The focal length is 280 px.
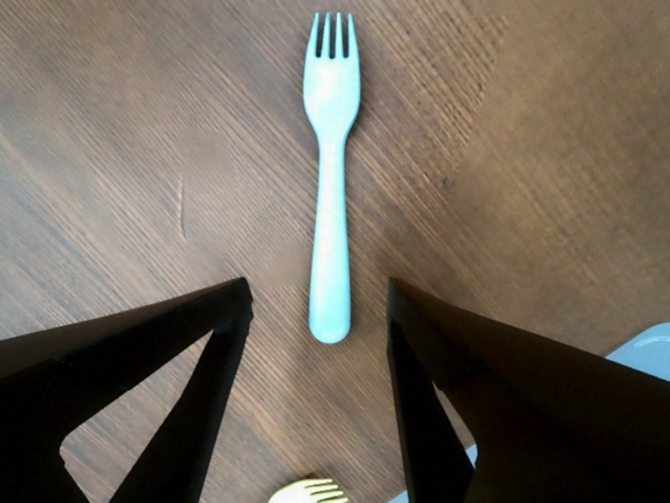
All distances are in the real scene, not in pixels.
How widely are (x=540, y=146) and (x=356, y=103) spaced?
0.09m

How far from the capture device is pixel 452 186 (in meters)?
0.14

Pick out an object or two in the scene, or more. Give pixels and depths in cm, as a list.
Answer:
- cream yellow fork (299, 495): 17.0 cm
- pale blue fork (324, 107): 12.6 cm

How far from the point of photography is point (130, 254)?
0.15 metres

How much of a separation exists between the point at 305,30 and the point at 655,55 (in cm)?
16.3

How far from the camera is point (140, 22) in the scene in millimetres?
133

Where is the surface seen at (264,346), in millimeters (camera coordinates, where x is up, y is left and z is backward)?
(-52, 39, -159)

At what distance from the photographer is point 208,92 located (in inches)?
5.40

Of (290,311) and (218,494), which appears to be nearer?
(290,311)

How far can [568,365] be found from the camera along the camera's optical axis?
1.21 inches

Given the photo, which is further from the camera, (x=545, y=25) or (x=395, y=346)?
(x=545, y=25)

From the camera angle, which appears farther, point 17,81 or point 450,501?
point 17,81

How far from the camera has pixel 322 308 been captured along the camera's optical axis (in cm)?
14.4

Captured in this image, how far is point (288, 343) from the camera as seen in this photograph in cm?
15.8

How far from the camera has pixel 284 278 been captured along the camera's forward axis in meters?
0.15

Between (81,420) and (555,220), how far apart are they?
0.598 feet

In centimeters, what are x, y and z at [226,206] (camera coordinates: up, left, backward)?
(2.3, 5.5, -14.6)

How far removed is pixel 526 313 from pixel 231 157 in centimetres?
17.4
